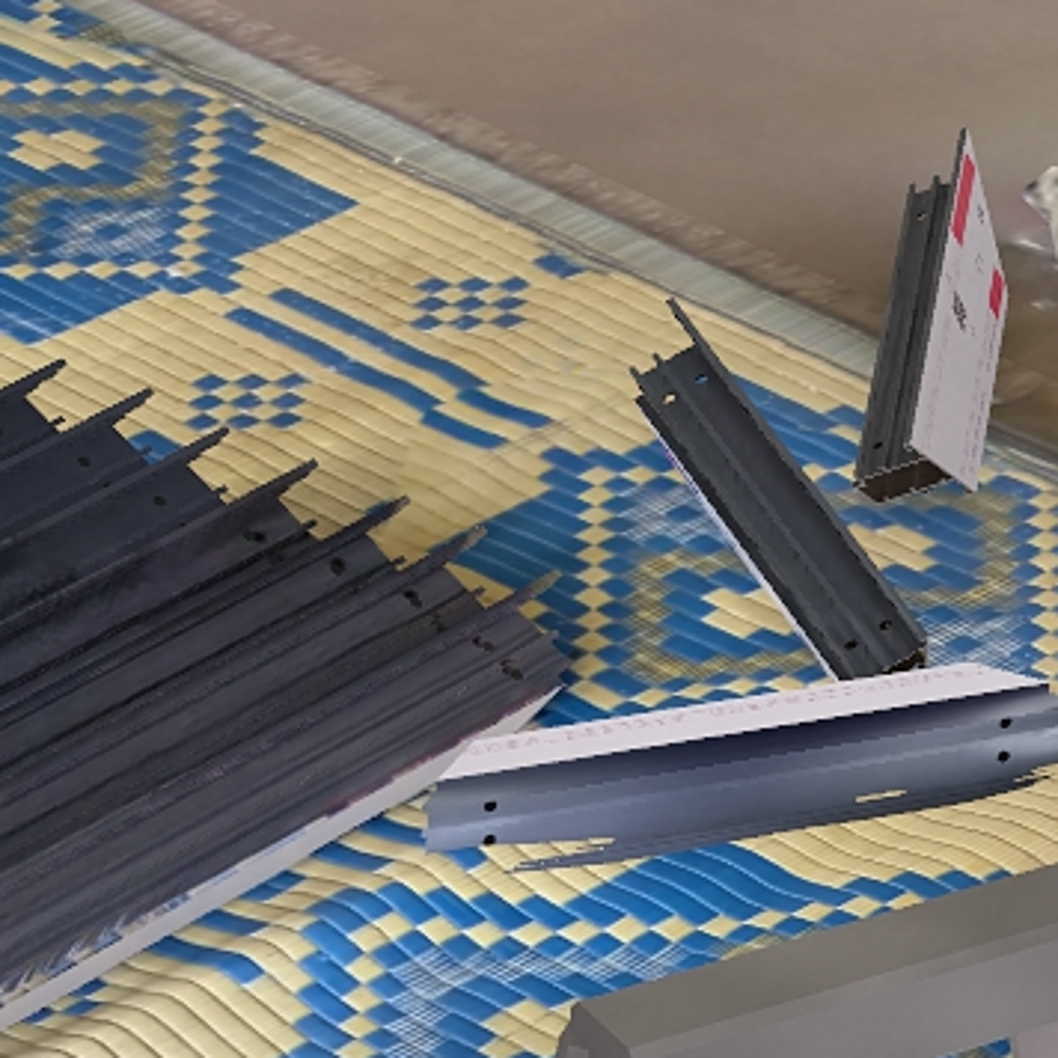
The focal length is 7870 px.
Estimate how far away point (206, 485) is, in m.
4.501
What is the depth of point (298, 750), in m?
4.245
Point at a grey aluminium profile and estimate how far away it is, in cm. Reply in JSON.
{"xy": [673, 800], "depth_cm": 427.8}
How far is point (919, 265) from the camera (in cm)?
478.7
